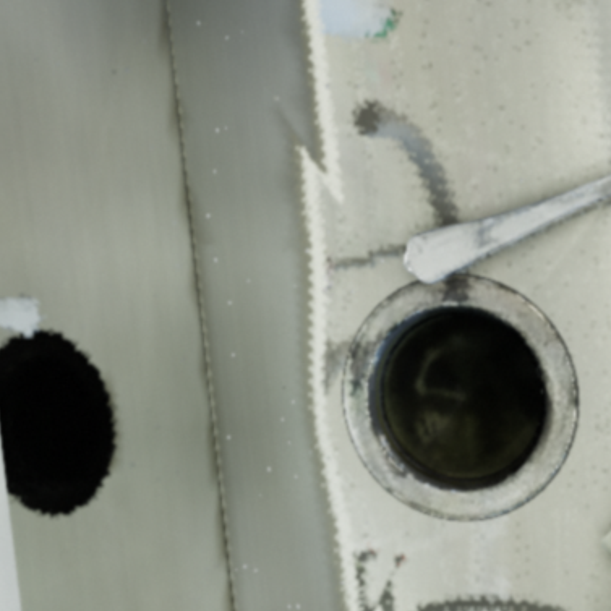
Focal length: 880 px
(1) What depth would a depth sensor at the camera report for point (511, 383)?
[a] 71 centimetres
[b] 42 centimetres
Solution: [b]
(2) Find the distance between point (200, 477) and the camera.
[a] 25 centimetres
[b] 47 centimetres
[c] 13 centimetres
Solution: [b]
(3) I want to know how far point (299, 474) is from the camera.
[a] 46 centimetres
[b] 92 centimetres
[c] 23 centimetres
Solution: [a]
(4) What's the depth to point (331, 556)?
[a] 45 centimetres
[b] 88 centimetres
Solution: [a]
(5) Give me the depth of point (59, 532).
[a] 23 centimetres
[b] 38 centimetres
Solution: [b]
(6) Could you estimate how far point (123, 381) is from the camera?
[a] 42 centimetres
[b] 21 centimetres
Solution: [a]
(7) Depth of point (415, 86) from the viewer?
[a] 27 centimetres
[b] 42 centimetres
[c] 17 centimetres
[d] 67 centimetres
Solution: [b]
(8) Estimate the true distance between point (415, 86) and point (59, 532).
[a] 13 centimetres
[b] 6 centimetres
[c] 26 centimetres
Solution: [c]
